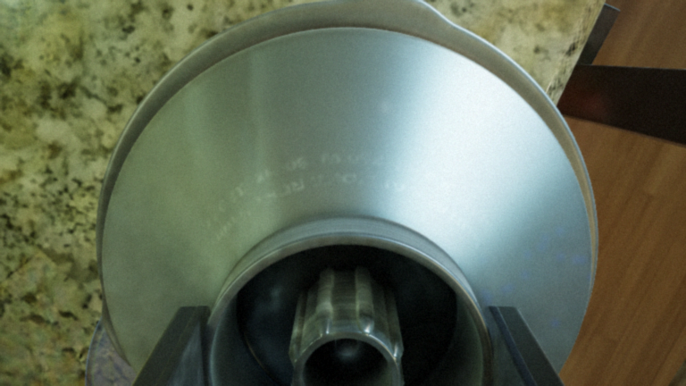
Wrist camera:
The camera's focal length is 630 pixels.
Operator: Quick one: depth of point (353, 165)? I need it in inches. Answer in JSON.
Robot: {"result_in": 5.0}
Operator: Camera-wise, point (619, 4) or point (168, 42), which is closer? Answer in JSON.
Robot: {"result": "point (168, 42)"}
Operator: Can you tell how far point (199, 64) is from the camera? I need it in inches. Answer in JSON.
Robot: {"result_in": 6.3}
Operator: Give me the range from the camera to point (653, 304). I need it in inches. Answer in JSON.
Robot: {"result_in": 52.3}
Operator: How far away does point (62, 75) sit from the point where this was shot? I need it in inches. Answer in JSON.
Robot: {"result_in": 12.6}
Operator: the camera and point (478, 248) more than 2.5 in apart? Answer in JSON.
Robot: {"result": true}
